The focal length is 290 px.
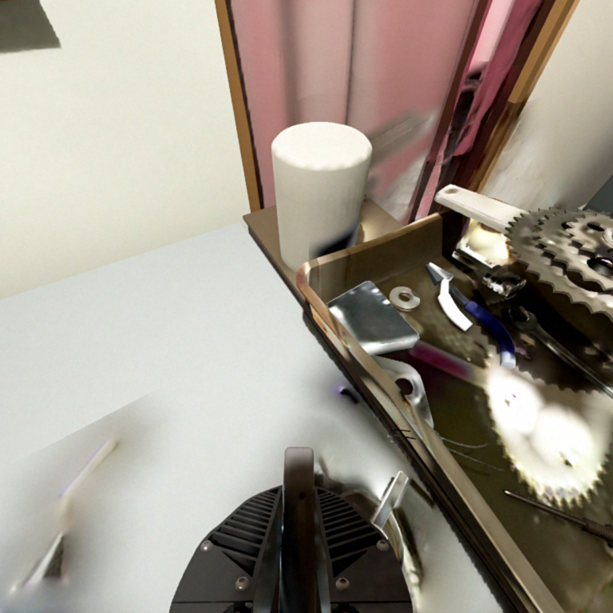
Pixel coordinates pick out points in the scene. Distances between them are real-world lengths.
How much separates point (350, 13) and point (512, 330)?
508 mm

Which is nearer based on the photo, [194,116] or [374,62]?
[194,116]

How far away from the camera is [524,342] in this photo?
1.100 ft

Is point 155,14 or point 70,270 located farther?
point 70,270

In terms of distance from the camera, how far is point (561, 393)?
0.299 metres

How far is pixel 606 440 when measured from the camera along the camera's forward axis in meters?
0.272

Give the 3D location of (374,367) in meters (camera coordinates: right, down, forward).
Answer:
(0.057, 0.051, 0.241)

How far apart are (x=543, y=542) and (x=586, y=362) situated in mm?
199

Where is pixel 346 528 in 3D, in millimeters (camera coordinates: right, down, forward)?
(15, 83, 108)

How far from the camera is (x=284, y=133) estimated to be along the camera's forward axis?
1.055 ft

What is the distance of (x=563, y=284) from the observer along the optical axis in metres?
0.220

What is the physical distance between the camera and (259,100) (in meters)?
0.455

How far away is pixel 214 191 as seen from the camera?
0.483 metres

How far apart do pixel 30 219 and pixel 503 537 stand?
0.586 meters

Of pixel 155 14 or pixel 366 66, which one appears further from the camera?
pixel 366 66

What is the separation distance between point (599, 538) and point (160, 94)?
625 mm

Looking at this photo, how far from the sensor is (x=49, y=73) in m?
0.303

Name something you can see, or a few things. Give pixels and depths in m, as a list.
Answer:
- chainring crankset (583, 239): 0.236 m
- ribbed metal cylinder (500, 278): 0.361 m
- off-white cylinder (326, 209): 0.316 m
- silver wrench (533, 322): 0.347 m
